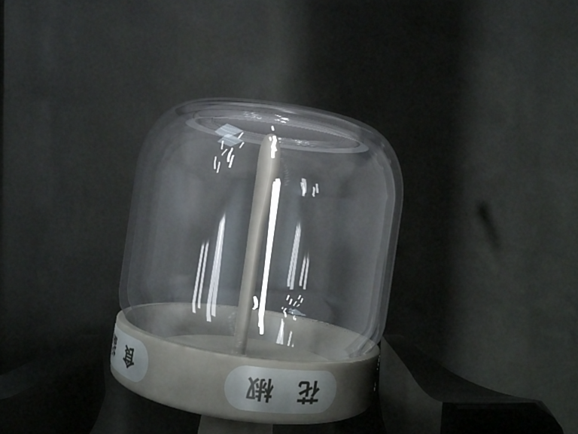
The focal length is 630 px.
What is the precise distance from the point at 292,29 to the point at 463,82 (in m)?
0.085

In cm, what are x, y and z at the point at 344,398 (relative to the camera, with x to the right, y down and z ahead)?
(1.4, 4.7, 16.4)

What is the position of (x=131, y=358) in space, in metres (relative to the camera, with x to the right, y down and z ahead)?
(-0.041, 0.037, 0.165)

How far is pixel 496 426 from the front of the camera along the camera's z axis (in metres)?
0.122

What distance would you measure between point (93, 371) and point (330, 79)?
138 millimetres

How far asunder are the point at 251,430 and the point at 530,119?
20.0cm

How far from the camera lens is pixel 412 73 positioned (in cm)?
26.3

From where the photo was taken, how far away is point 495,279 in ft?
0.958

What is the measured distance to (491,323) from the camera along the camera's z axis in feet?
0.961

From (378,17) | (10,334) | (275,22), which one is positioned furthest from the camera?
(378,17)

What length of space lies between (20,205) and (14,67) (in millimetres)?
43

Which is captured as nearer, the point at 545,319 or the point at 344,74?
the point at 344,74

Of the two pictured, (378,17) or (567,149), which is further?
(567,149)

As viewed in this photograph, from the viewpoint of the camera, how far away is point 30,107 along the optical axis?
19.8 cm

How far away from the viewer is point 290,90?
238 mm

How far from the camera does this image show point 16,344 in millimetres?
201

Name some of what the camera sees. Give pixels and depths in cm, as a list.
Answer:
- clear lidded container (269, 249): 15.2 cm

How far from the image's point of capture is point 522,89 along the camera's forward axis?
292 mm
